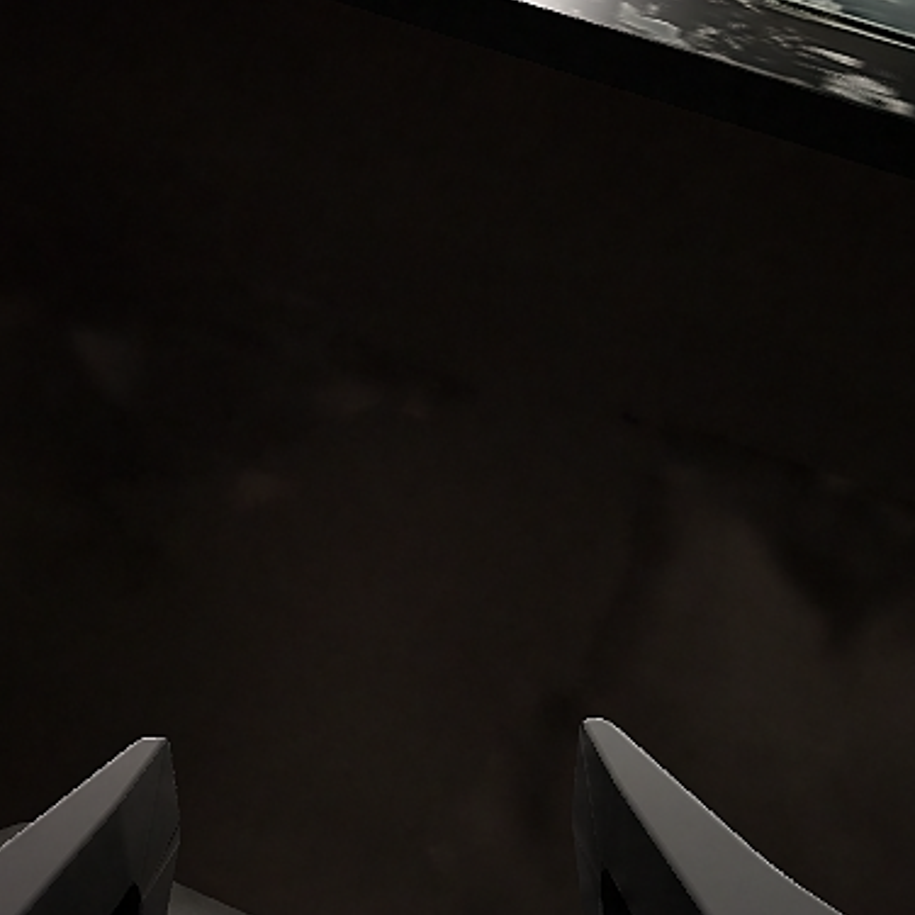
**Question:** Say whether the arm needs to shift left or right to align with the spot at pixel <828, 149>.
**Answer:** right

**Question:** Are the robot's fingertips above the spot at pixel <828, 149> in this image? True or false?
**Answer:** False.

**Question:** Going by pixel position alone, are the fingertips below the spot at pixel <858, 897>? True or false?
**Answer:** False.

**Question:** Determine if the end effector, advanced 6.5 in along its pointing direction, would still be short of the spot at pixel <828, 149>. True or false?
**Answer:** True.

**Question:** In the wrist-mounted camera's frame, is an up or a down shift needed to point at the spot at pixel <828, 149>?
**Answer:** up

